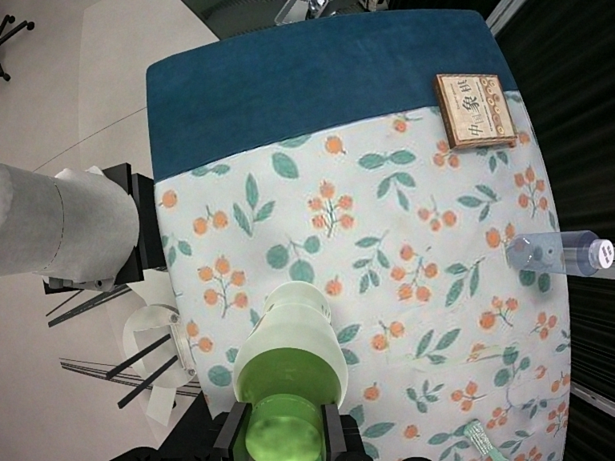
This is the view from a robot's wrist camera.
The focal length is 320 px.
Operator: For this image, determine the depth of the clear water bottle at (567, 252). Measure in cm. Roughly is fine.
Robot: 27 cm
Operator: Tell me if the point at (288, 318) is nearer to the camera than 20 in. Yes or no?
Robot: yes
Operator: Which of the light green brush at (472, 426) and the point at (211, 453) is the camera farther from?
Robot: the light green brush at (472, 426)
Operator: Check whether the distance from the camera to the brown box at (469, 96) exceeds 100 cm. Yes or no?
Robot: no
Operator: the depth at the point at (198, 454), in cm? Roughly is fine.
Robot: 8 cm
